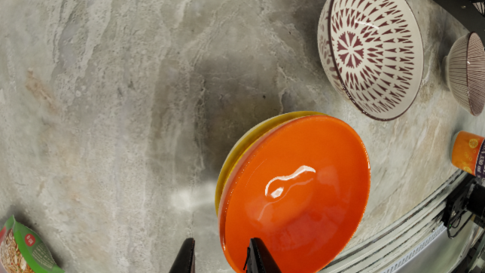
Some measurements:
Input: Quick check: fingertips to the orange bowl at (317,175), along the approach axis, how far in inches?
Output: 2.8
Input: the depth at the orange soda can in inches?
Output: 7.5
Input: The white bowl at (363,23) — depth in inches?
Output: 6.0
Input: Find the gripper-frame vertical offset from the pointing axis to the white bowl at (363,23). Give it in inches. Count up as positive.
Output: 4.6
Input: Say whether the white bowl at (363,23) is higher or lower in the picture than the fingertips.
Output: higher
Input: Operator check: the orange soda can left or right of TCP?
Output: right
